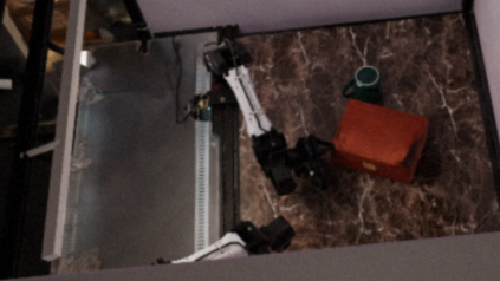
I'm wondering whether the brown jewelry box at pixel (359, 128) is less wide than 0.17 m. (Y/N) N
